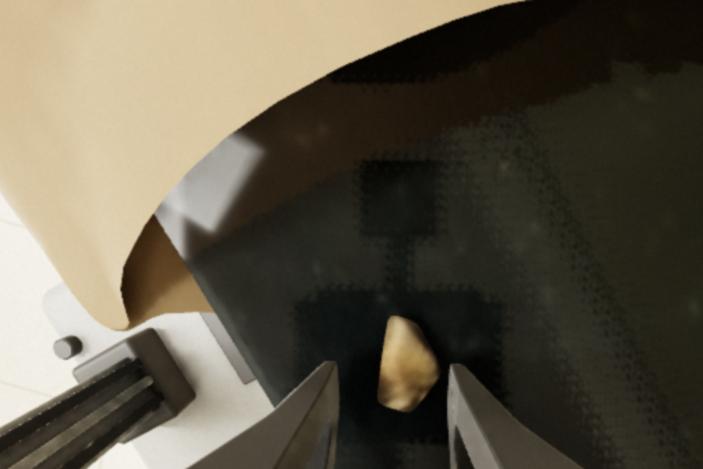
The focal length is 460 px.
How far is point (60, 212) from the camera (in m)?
0.107
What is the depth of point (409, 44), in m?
0.110
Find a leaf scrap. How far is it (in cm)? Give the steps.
Pixel: (409, 367)
Opposite edges: (404, 411), (417, 325)
Size in pixels = √((417 − 404)² + (411 − 325)²) = 87 px
True size ≈ 2.4 cm
Distance from the camera = focal length × true size ÷ size in pixels = 460 × 2.4 ÷ 87 = 12.7 cm
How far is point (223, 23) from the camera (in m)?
0.063
